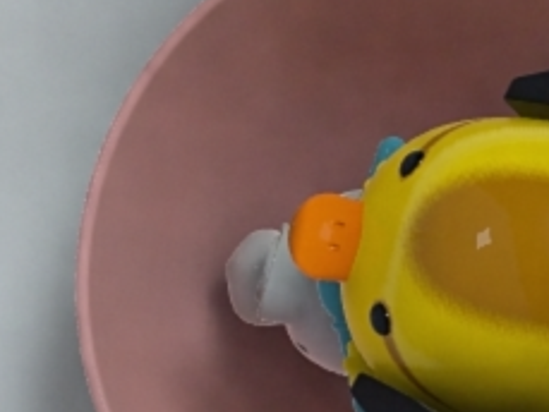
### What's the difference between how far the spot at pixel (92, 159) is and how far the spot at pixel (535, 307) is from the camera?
~142 mm

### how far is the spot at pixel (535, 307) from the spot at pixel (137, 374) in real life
~107 mm

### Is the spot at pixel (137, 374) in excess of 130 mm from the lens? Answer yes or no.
Yes

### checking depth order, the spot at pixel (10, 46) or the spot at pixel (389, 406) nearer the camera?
The spot at pixel (389, 406)

